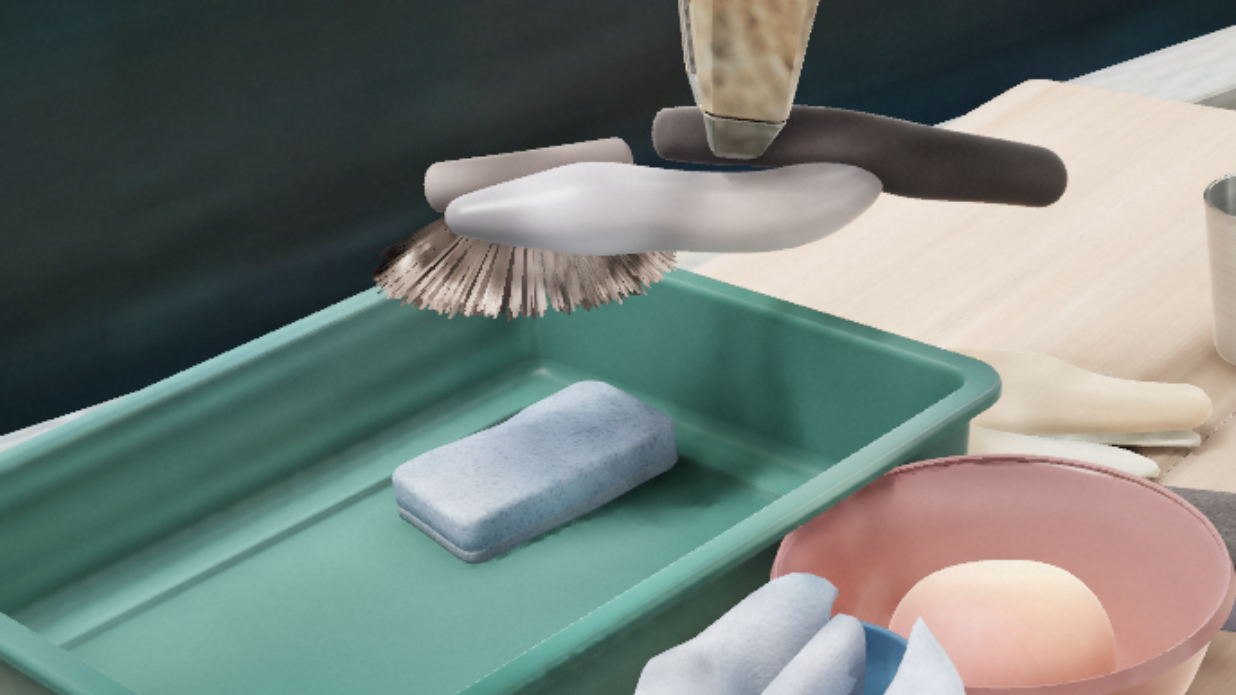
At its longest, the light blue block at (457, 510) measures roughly 0.11 m.
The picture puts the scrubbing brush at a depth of 0.79 m.
